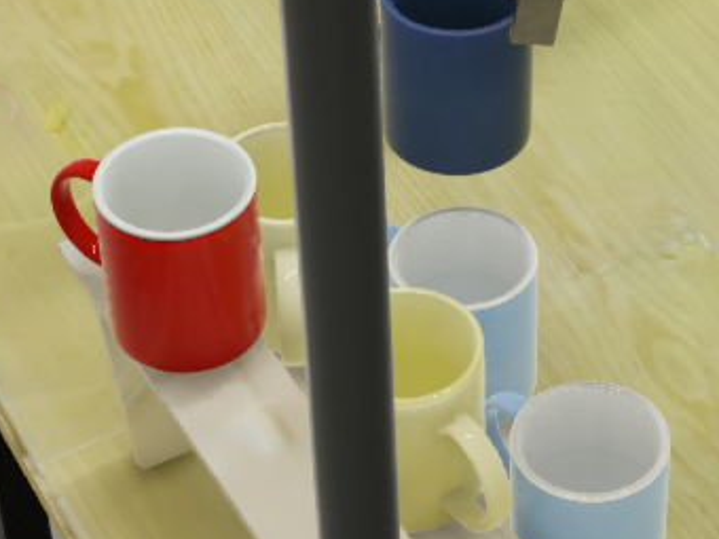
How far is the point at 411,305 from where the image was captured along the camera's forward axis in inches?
55.06

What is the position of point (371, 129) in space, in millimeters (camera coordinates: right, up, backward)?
(3, 32, -642)

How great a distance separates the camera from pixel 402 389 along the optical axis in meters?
1.442

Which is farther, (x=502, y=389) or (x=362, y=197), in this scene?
(x=502, y=389)

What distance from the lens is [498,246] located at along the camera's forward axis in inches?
60.13

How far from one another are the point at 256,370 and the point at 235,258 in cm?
7.0

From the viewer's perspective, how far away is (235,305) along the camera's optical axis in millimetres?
1392

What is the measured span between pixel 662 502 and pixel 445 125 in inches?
8.83

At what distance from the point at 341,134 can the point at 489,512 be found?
0.732m

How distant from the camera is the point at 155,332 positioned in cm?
139.3

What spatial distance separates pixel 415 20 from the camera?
4.889 feet

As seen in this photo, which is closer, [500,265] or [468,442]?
[468,442]

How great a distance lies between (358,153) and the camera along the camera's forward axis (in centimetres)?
64.4

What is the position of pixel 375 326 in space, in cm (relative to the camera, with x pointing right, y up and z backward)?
(0.4, -1.4, -68.5)

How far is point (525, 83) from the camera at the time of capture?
1458mm

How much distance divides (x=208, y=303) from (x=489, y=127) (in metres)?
0.184

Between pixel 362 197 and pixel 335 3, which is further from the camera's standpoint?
pixel 362 197

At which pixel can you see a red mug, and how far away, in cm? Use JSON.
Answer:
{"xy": [191, 267], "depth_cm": 136.0}
